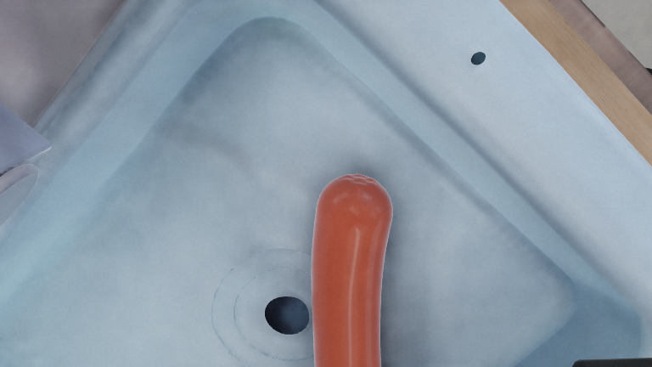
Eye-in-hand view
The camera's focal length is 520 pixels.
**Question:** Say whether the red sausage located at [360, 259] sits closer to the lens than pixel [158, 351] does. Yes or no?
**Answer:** yes

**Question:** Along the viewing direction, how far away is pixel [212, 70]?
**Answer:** 181 mm

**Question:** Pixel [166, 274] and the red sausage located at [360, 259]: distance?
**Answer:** 82 mm

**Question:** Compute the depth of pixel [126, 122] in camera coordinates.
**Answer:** 153 mm

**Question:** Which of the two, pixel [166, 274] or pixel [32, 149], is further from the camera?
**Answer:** pixel [166, 274]

